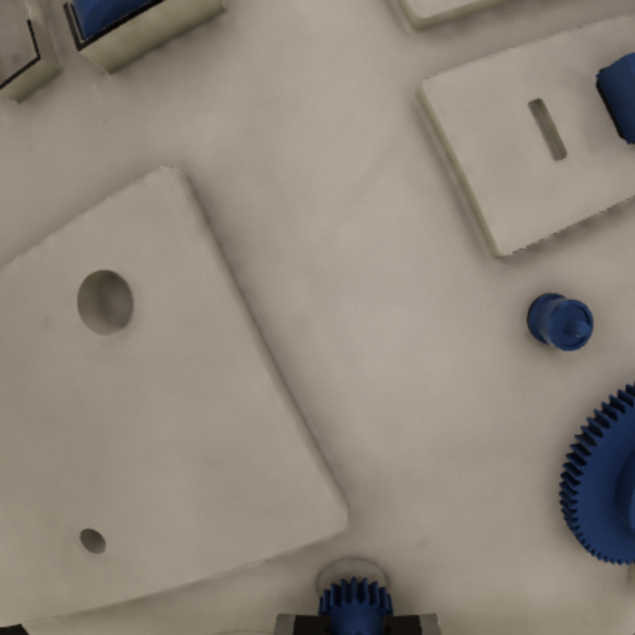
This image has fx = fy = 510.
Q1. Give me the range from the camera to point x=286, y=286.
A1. 13.2 centimeters or so.

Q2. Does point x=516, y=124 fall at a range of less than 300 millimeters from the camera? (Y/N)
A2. Y

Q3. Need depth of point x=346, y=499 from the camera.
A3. Point x=346, y=499 sits about 13.8 centimeters away.

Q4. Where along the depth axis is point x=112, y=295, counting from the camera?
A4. 13.6 centimeters, roughly.

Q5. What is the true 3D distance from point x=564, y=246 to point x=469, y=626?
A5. That's roughly 12.7 centimeters.

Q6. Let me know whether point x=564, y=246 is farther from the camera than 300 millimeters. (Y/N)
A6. N

